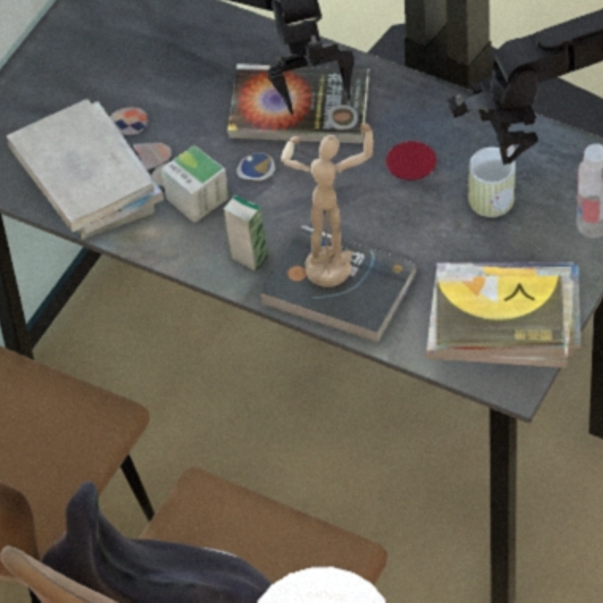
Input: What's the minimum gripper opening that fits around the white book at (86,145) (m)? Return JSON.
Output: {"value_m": 0.16}
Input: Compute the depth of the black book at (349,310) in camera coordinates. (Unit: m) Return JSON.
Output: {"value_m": 4.50}
